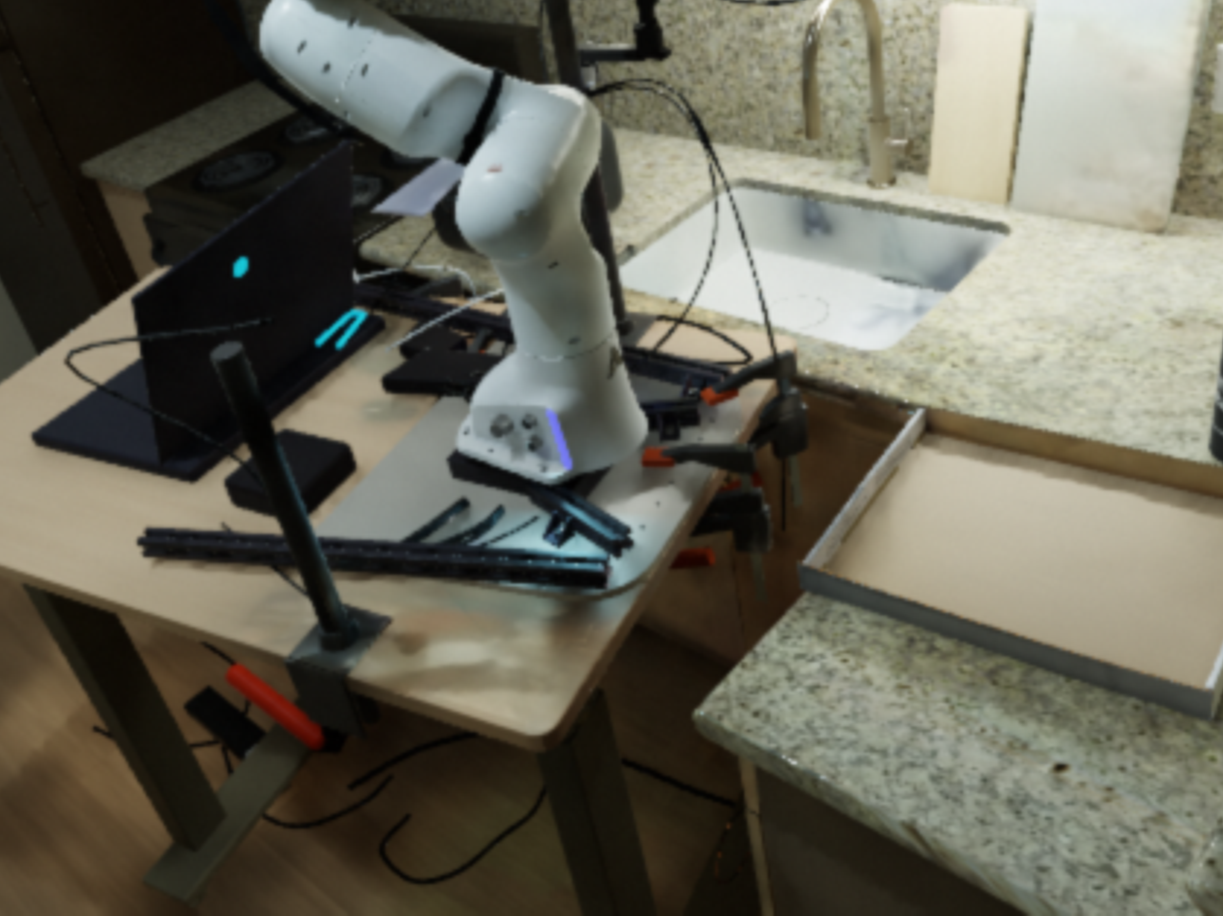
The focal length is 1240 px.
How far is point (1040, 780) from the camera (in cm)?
111.9
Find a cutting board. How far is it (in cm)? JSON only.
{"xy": [1110, 129], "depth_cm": 181.7}
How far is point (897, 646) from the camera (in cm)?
128.3
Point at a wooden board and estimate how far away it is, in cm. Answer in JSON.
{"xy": [973, 141], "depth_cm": 198.8}
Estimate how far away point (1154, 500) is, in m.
1.38
